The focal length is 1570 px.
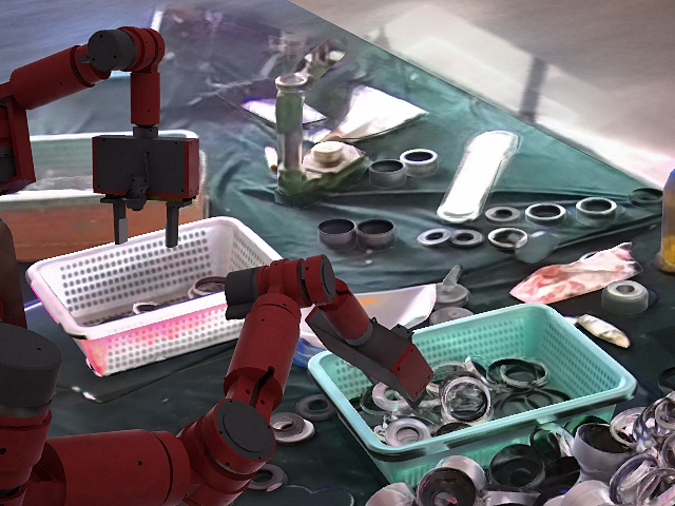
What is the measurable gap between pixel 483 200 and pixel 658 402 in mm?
958

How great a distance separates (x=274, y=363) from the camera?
5.435 ft

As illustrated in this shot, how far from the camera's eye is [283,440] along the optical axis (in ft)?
6.829

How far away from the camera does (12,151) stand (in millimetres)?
2290

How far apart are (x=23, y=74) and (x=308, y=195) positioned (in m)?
0.665

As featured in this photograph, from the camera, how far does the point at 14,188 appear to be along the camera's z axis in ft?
7.558

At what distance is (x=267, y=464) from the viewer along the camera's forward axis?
2032 millimetres

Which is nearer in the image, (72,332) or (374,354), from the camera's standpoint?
(374,354)

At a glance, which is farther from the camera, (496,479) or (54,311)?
(54,311)

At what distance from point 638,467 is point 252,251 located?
33.69 inches

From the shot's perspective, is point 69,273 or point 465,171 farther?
point 465,171

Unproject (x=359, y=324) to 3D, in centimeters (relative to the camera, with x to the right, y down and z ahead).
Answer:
(2.6, 8.4, 185.7)

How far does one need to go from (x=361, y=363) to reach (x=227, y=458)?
39.7 centimetres

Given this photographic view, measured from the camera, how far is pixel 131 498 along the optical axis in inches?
58.93

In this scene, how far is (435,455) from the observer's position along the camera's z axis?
194.4 centimetres

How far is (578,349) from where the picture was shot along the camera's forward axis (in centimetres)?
212.0

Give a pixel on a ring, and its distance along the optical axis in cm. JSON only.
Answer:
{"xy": [452, 389], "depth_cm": 212.6}

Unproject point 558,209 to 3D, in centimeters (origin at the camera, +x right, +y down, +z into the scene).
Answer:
(37.7, -7.5, 267.7)
